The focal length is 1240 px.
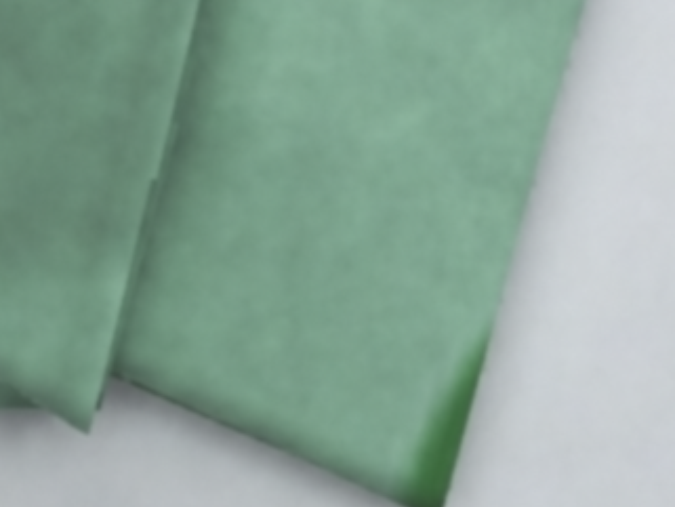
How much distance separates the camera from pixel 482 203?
25.5cm

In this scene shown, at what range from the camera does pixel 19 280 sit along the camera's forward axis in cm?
23.2

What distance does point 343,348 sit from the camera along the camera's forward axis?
0.834 ft

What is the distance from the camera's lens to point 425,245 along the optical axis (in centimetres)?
25.4

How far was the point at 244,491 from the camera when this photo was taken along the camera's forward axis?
0.27m

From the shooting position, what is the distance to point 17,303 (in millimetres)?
233

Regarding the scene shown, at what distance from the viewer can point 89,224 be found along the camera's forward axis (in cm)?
23.1

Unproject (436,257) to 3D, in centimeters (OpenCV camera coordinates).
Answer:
(2.0, 0.1, 25.5)

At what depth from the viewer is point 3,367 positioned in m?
0.23

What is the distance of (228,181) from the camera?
245mm
